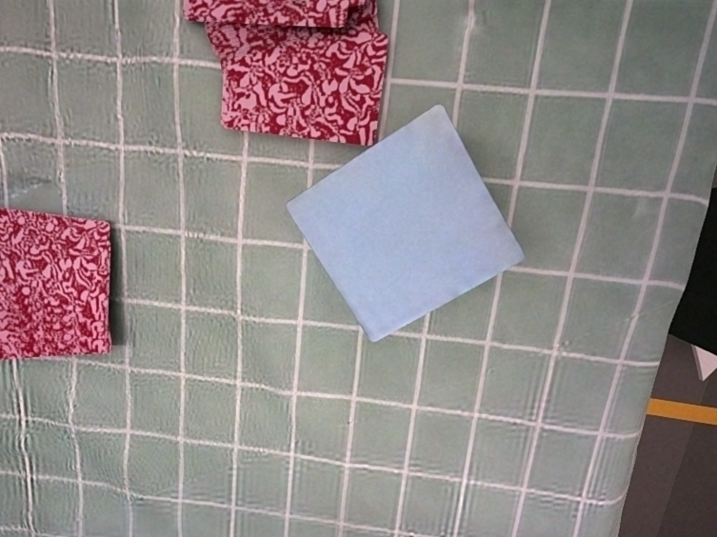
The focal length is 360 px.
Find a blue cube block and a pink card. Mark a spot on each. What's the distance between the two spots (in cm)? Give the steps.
Blue cube block: pixel (405, 237), depth ≈ 14.1 cm
Pink card: pixel (51, 280), depth ≈ 22.4 cm
Gap in the image plane ≈ 21.1 cm
Depth gap = 22.4 - 14.1 = 8.3 cm
Total distance = √(gap in the image plane² + depth gap²) = √(21.1² + 8.3²) = 22.7 cm
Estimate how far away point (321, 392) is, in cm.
23.2
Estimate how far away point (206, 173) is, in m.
0.207
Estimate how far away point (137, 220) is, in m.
0.220
